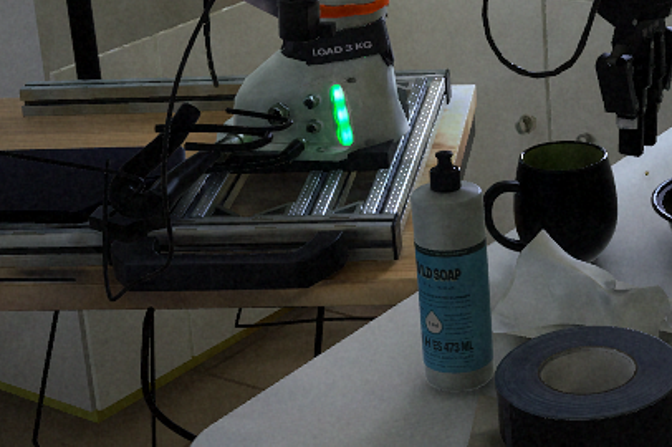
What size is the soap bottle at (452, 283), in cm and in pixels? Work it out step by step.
Physical span ≈ 17.9 cm
Edges: (446, 192), (461, 390)
Apparent span = sqrt((461 - 446)^2 + (390 - 192)^2) = 199 px
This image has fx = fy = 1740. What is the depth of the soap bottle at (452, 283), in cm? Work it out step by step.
Distance from the camera = focal length * physical span / apparent span = 1740 * 17.9 / 199 = 156.5 cm
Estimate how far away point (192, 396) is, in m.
3.140
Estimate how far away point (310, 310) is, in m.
3.455
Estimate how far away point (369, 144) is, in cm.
194.9
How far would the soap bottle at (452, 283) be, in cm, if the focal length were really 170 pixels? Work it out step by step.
Distance from the camera = focal length * physical span / apparent span = 170 * 17.9 / 199 = 15.3 cm
